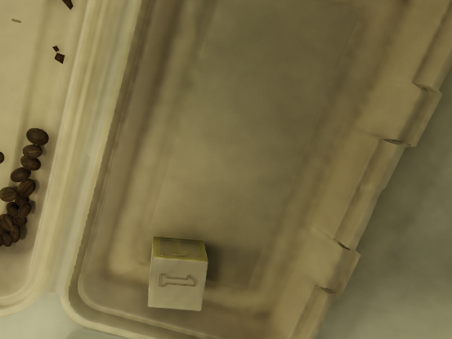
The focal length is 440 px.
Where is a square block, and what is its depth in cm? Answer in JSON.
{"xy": [167, 267], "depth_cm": 22.8}
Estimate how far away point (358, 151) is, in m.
0.224
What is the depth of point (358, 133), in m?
0.226
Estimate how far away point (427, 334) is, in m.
0.278
